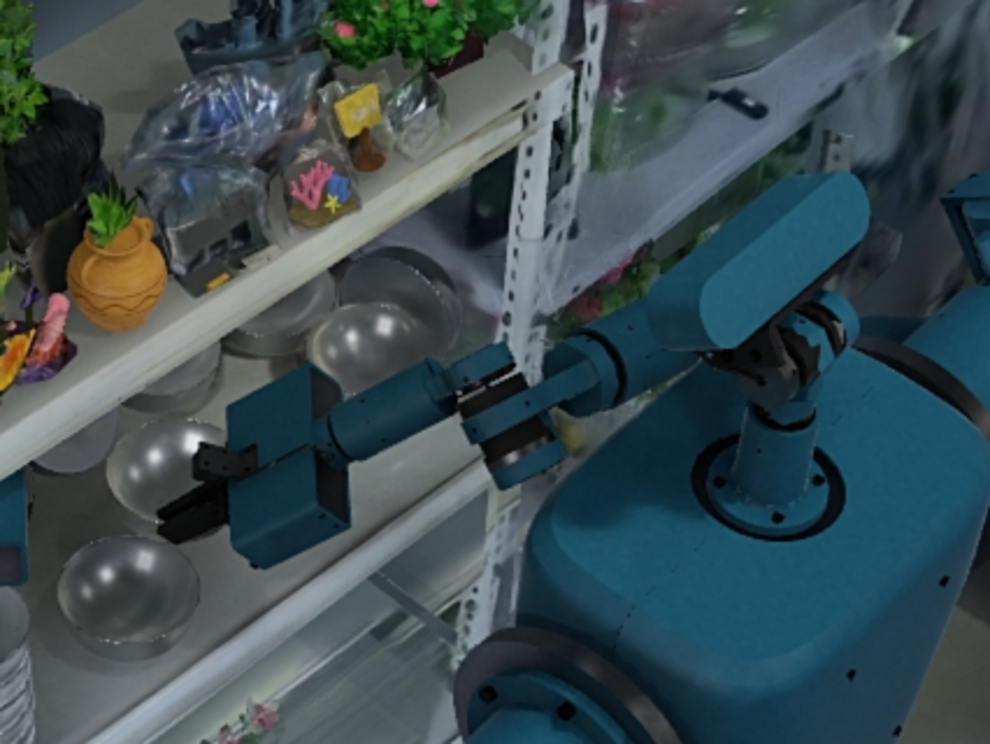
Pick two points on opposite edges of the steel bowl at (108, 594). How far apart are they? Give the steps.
Actual size ≈ 11.4 cm
Edge pixels: (58, 598), (199, 598)
Size in pixels = 199 - 58 = 141 px
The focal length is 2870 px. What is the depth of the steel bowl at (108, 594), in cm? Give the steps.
Depth = focal length · actual size / size in pixels = 2870 · 11.4 / 141 = 232.0 cm
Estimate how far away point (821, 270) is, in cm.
161.2
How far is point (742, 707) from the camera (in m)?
1.61
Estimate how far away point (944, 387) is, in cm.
179.7
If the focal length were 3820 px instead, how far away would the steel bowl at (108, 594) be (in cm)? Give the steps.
Depth = focal length · actual size / size in pixels = 3820 · 11.4 / 141 = 308.9 cm
